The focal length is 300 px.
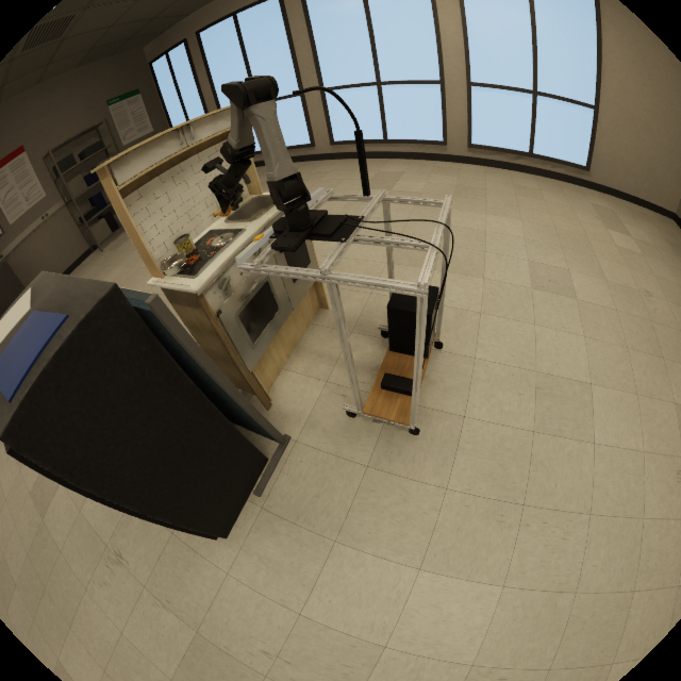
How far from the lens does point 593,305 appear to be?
1349mm

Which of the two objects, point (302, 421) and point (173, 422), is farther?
point (302, 421)

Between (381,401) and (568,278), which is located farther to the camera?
(568,278)

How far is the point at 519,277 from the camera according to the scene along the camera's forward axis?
5.218ft

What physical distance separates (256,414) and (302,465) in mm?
316

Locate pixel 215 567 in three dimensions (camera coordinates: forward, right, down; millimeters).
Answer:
(839, -466, 847)

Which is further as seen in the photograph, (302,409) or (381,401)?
(302,409)

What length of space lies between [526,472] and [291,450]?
920 mm

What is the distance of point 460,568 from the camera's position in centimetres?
74.4

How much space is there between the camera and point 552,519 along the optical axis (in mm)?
762

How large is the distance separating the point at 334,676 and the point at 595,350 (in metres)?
1.789

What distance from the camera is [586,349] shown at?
1181mm

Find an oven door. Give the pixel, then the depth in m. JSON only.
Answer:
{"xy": [251, 337], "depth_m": 1.075}

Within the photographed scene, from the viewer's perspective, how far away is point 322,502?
98.4 cm

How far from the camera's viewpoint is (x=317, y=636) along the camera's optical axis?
2.135ft

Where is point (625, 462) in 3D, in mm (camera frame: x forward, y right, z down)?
(790, 1187, 508)

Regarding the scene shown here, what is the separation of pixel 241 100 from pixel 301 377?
112.1cm

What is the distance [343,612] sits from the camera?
70.6 centimetres
